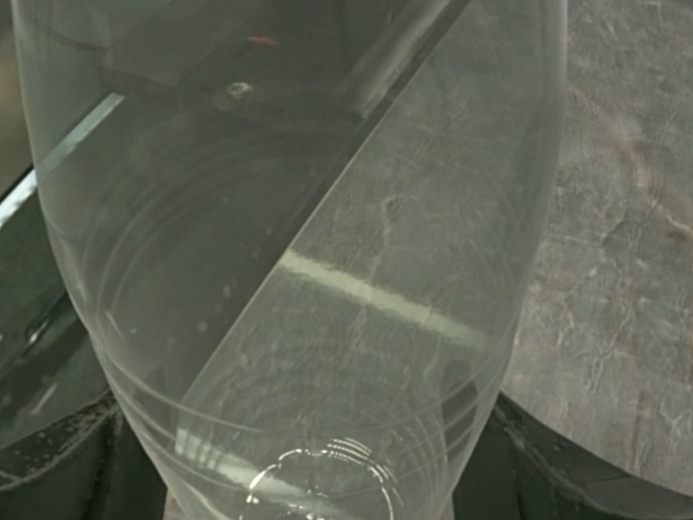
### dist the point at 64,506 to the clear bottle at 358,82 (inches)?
About 2.9 in.

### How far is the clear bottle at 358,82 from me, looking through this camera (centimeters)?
The camera is 4.3 cm from the clear bottle at 358,82.

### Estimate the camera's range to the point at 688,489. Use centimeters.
I'd estimate 22.6 cm.

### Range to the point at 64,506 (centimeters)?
8.3 cm.

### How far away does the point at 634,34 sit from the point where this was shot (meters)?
Around 0.410 m.

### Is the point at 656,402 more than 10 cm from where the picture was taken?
yes

